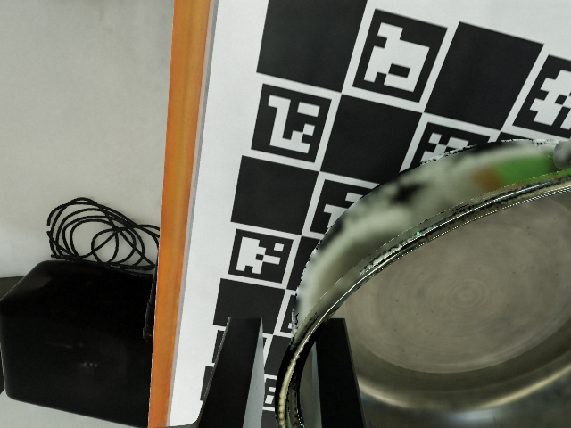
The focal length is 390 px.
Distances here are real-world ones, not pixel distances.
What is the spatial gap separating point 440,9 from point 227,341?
0.264 ft

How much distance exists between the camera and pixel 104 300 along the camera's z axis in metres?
0.812

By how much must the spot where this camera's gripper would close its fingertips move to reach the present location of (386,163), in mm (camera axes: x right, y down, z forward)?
(25, -44, 9)

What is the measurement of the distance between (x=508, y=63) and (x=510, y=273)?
4.8 cm

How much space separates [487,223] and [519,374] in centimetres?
5.5

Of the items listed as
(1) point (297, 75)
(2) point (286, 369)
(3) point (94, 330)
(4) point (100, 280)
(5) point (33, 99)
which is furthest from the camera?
(4) point (100, 280)

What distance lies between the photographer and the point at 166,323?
0.194m

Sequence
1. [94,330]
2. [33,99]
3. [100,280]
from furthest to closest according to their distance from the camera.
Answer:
[100,280], [94,330], [33,99]

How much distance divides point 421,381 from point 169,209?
0.369 ft

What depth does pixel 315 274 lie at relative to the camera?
0.076m

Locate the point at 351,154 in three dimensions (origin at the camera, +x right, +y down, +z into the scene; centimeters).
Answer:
(1.6, -1.5, 9.7)

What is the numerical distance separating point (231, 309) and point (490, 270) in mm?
75

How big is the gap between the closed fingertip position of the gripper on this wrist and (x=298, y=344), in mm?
26

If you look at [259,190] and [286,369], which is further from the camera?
[259,190]

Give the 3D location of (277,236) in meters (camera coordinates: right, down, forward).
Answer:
(-0.002, 0.006, 0.109)

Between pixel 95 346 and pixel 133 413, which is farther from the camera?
pixel 133 413

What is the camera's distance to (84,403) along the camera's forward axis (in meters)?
0.898

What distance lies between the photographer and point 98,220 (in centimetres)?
84.2

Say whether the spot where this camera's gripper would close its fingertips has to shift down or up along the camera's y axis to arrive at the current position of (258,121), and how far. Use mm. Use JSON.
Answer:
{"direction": "up", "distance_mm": 53}

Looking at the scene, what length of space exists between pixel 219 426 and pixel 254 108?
6.6 cm

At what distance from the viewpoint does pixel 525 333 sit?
0.103 metres

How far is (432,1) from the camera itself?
80 millimetres

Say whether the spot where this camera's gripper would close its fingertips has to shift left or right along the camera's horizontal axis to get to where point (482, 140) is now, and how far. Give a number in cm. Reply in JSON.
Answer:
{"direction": "right", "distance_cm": 4.8}

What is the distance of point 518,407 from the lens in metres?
0.110

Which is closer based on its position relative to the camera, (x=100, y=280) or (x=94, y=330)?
(x=94, y=330)

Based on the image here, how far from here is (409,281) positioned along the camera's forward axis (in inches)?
3.73

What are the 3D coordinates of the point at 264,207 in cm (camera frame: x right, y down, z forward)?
(-0.6, -0.2, 10.5)
